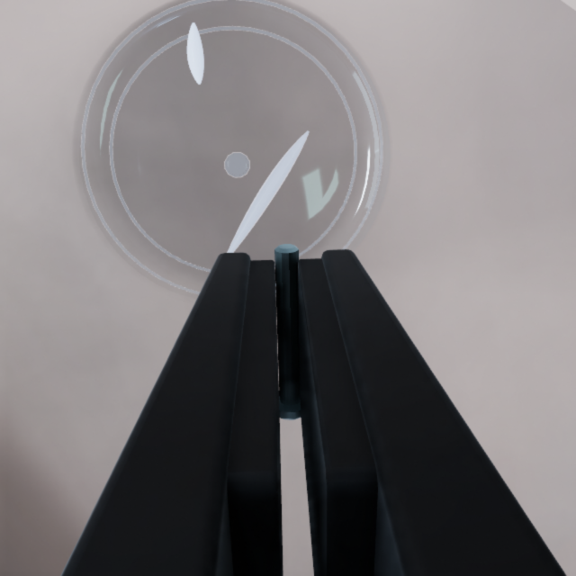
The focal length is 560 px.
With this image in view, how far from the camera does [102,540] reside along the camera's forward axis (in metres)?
0.03

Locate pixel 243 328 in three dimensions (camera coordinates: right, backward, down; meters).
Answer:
(-0.004, -0.051, 0.004)

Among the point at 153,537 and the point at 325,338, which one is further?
the point at 325,338

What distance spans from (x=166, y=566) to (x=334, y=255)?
0.154 ft

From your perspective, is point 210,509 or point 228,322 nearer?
point 210,509

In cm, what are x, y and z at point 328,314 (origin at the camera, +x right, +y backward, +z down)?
(0.4, -5.4, 0.3)

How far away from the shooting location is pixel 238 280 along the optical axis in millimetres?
61

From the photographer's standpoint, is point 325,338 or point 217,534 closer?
point 217,534

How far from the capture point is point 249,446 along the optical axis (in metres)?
0.04

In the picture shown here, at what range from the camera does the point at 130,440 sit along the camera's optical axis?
35 mm

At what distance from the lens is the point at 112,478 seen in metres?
0.03

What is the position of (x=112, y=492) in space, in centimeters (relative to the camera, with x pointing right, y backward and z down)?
(-1.0, -3.1, 1.1)

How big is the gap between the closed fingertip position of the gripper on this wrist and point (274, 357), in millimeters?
28

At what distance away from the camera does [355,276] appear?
61mm

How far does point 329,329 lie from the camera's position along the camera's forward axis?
0.167 ft

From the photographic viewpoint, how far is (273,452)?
0.04m

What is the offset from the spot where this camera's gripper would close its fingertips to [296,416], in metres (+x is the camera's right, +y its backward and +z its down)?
(0.001, -0.001, 0.011)

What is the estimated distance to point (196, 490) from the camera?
0.03m
